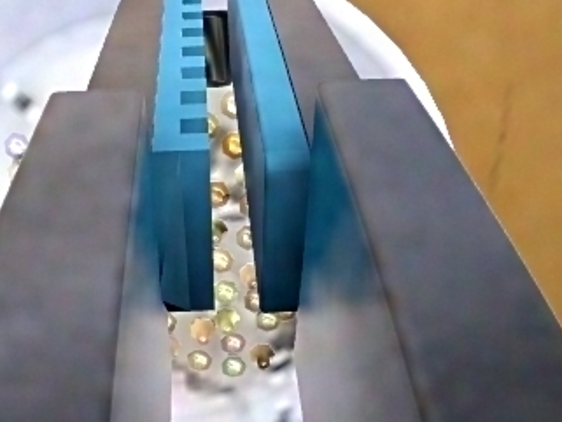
<question>Judging from the image, how far is the spot at pixel <170, 314> from the spot at pixel <165, 277>?
(a) 0.05 metres
(b) 0.17 metres
(c) 0.03 metres
(d) 0.09 metres</question>
<answer>(d)</answer>
<question>Estimate the distance between the camera and the spot at pixel <170, 314>.
(a) 0.13 metres
(b) 0.07 metres
(c) 0.04 metres</question>
<answer>(a)</answer>
<question>I'd like the distance from the camera to the spot at pixel <414, 377>. Round it.</question>
<answer>0.02 metres</answer>
<question>Please report the distance between the lens and the spot at pixel <13, 35>.
(a) 0.19 metres
(b) 0.10 metres</question>
<answer>(b)</answer>
<question>What distance separates the spot at pixel <414, 377> from the spot at pixel <389, 9>?
(a) 0.11 metres
(b) 0.15 metres</question>
<answer>(a)</answer>
<question>In terms of distance from the camera, does the spot at pixel <282, 316> exceed the spot at pixel <165, 277>?
(a) No
(b) Yes</question>
<answer>(b)</answer>
<question>Would the spot at pixel <363, 65> be more than 0.21 metres from the camera in this shot?
(a) Yes
(b) No</question>
<answer>(b)</answer>
<question>Tell me how far into the scene the spot at pixel <389, 9> sits, measured from the camera.
(a) 0.59 metres
(b) 0.12 metres
(c) 0.20 metres
(d) 0.35 metres</question>
<answer>(b)</answer>
